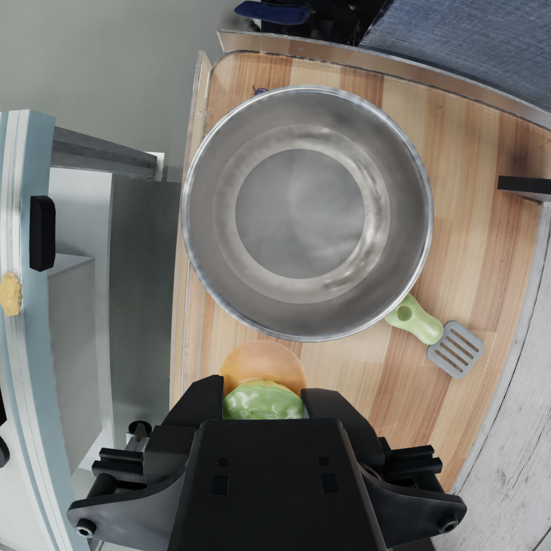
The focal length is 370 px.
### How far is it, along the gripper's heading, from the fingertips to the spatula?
About 84 mm.

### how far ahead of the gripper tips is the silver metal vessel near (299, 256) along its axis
About 89 mm.

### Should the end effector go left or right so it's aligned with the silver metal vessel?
Right.

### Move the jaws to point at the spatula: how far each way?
Right by 99 mm, up by 5 mm.

